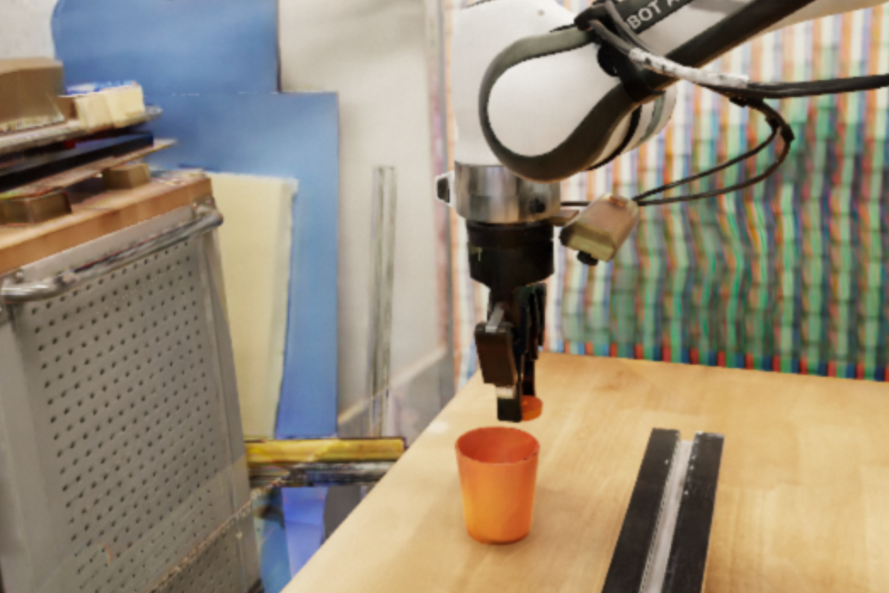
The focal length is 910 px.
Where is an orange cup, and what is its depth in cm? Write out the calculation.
Pixel: (499, 493)
Endpoints: (497, 426), (497, 545)
Span in the image = 545 − 426 = 119 px
Real span ≈ 10.6 cm
Distance = focal length × real span ÷ span in the image = 910 × 10.6 ÷ 119 = 81.1 cm
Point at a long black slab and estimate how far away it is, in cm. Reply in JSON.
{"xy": [676, 510], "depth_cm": 76.7}
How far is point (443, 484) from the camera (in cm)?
92.9
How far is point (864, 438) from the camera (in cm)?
96.7
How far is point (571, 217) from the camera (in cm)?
74.4
